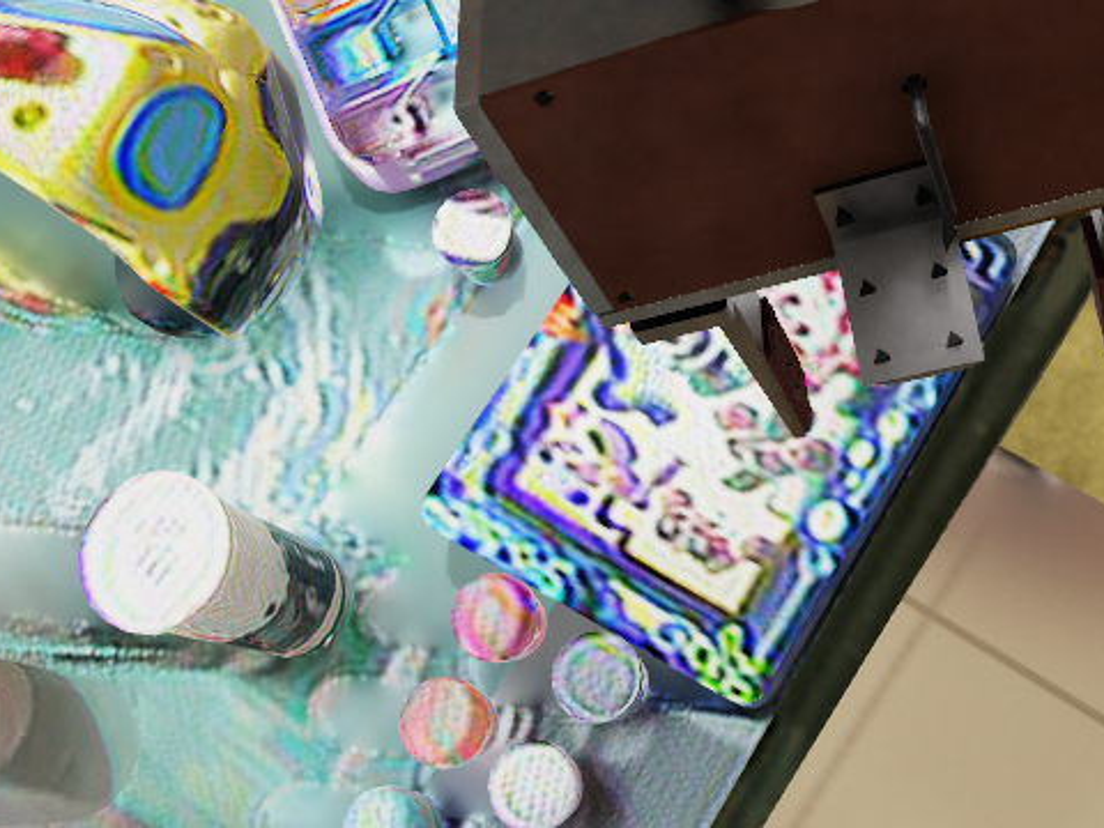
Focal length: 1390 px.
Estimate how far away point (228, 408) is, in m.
0.599
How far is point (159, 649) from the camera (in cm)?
57.5
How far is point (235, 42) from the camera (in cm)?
59.9
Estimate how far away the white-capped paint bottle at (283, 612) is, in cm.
52.3
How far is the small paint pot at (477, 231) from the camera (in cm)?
57.6
